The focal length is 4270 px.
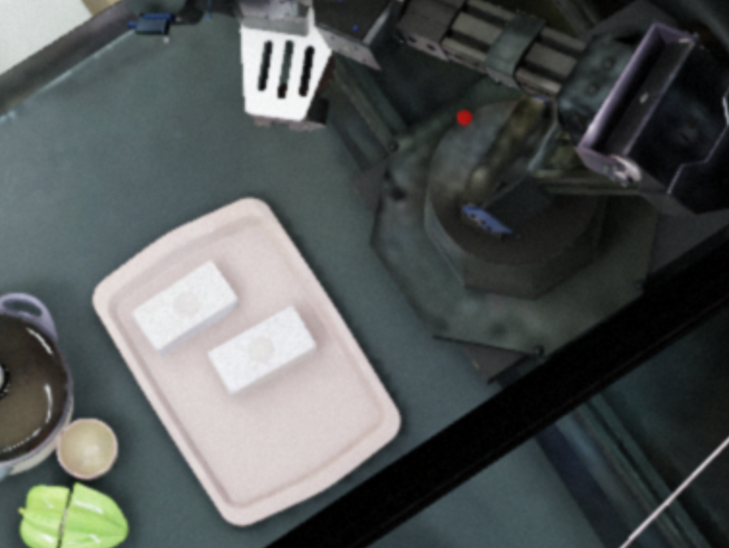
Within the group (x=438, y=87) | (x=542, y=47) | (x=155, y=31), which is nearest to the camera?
(x=542, y=47)

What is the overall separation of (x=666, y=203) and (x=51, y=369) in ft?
1.828

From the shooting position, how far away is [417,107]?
3197mm

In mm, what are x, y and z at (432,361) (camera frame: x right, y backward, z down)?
(50, -3135, 64)

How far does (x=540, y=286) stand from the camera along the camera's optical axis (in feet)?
10.135

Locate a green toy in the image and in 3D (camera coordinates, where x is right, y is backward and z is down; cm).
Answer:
(45, 521), at (-22.8, -306.7, 17.7)

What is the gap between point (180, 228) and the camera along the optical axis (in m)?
3.166

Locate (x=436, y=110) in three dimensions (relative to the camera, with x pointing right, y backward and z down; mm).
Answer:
(53, -3162, -121)

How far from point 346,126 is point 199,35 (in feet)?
0.437

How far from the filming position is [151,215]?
10.445 feet

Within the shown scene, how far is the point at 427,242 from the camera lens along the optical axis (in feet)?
10.274

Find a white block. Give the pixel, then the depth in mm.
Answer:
(230, 359), 3121 mm

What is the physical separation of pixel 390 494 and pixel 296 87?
120.6 cm

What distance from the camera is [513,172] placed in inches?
116.96

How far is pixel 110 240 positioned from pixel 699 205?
2.007ft

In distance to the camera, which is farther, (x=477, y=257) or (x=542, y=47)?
(x=477, y=257)

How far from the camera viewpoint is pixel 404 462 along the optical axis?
1.779m

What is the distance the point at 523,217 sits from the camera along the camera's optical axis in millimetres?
2975
